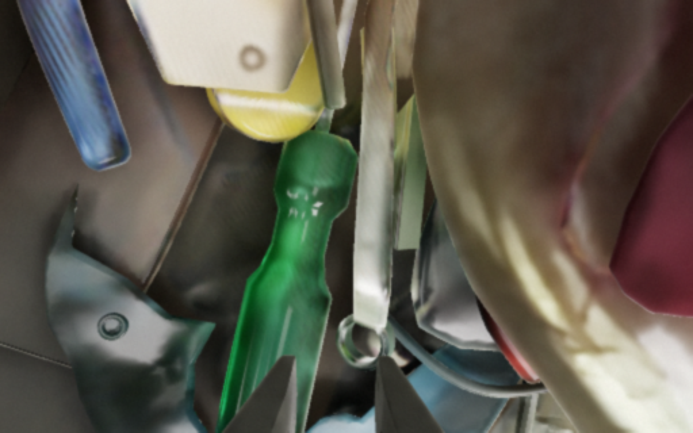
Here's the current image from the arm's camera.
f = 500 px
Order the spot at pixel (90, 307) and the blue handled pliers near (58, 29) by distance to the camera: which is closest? The blue handled pliers near (58, 29) is closer to the camera.
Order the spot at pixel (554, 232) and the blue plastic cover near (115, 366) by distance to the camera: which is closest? The spot at pixel (554, 232) is closer to the camera.
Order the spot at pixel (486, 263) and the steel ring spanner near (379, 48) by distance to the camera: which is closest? The spot at pixel (486, 263) is closer to the camera.
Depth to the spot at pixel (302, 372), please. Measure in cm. I'd estimate 14.7 cm.
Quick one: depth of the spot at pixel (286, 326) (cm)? Estimated at 14.2 cm.
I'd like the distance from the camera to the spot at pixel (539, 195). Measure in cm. Depth: 10.4 cm.
